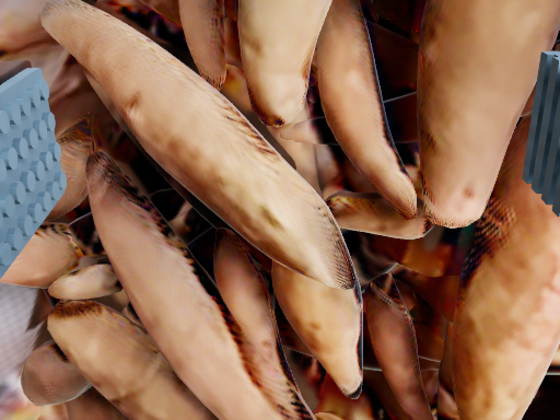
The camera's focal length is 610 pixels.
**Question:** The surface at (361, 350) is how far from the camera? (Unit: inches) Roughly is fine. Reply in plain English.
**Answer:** The distance between the lens and the surface at (361, 350) is 8 in.

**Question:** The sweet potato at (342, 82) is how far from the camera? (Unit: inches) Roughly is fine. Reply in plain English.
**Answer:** The distance between the lens and the sweet potato at (342, 82) is 7 in.

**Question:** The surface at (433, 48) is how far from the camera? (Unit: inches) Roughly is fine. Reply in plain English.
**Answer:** The distance between the lens and the surface at (433, 48) is 6 in.

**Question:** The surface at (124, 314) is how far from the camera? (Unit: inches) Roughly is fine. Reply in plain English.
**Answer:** The distance between the lens and the surface at (124, 314) is 9 in.

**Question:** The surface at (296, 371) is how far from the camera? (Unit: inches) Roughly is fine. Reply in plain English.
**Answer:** The distance between the lens and the surface at (296, 371) is 9 in.

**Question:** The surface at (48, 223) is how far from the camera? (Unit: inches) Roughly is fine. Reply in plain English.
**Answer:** The distance between the lens and the surface at (48, 223) is 10 in.

